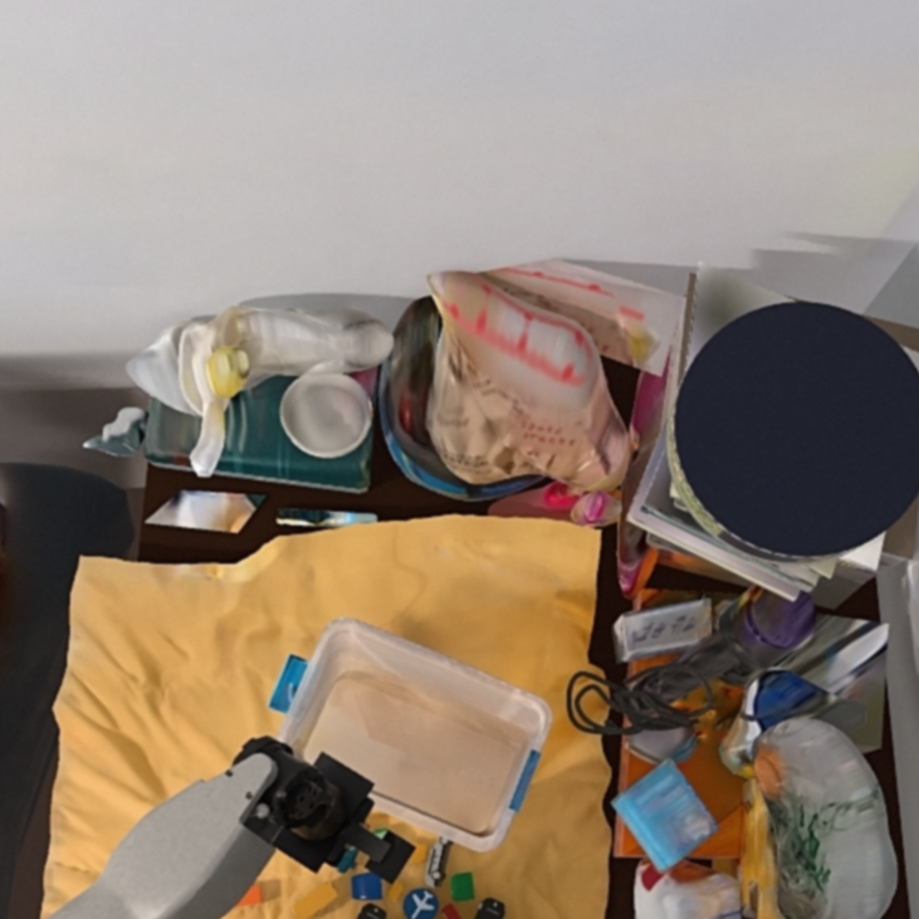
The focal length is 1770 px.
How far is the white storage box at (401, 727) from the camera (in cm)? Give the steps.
Actual size: about 30.1 cm
Edges: (279, 677), (531, 782)
Size in pixels = sqrt((531 - 279)^2 + (782 - 677)^2) = 273 px
Depth = focal length * actual size / size in pixels = 1770 * 30.1 / 273 = 195.2 cm
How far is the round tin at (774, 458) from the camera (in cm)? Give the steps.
Actual size: about 26.8 cm
Edges: (704, 529), (893, 340)
Size in pixels = sqrt((893 - 704)^2 + (529 - 340)^2) = 267 px
Depth = focal length * actual size / size in pixels = 1770 * 26.8 / 267 = 177.7 cm
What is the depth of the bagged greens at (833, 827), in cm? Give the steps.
Actual size: about 12.6 cm
Edges: (776, 838), (887, 818)
Size in pixels = sqrt((887 - 776)^2 + (838 - 818)^2) = 113 px
Depth = focal length * actual size / size in pixels = 1770 * 12.6 / 113 = 197.4 cm
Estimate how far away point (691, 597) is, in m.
2.05
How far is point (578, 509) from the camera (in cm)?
199.7
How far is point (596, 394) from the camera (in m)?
1.95
